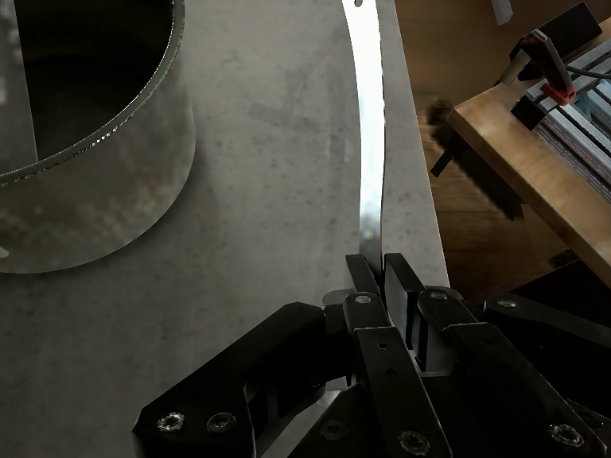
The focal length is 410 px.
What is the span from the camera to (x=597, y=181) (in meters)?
0.502

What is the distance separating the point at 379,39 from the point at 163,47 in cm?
13.1

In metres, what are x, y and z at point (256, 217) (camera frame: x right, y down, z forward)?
(-0.030, -0.007, 0.254)

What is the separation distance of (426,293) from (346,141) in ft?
0.588

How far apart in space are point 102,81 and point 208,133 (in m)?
0.077

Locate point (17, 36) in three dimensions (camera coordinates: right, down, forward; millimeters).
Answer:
(-137, -91, 193)

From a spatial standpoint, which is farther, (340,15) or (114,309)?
(340,15)

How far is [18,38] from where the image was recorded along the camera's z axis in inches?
7.70

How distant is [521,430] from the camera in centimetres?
7.0

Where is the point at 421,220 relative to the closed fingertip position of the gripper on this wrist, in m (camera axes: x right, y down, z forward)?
(0.049, -0.025, 0.098)

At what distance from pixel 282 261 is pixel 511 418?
17.9cm

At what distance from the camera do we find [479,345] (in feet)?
0.304

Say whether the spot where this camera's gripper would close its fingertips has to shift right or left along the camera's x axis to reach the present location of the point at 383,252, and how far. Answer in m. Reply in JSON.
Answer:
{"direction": "right", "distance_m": 0.021}

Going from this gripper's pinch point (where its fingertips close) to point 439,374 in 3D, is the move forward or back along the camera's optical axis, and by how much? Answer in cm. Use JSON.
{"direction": "back", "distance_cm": 7.4}

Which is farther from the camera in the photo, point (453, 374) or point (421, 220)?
point (421, 220)

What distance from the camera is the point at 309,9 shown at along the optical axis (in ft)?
1.093

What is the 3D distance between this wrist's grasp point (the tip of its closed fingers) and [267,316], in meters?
0.084

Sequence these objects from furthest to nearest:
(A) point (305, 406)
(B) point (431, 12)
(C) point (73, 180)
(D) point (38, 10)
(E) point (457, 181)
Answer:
(B) point (431, 12)
(E) point (457, 181)
(D) point (38, 10)
(C) point (73, 180)
(A) point (305, 406)

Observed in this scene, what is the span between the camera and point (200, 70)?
295mm

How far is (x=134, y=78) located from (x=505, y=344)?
273 millimetres

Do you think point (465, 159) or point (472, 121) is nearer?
point (472, 121)

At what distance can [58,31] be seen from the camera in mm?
264

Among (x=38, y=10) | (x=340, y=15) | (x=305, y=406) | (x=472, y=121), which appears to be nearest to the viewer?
(x=305, y=406)

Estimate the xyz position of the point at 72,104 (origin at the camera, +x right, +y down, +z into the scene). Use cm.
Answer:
(-14.8, -7.9, 25.9)

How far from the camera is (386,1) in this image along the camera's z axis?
0.349m

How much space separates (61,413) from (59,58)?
0.221 meters

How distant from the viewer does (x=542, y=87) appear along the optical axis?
518 mm
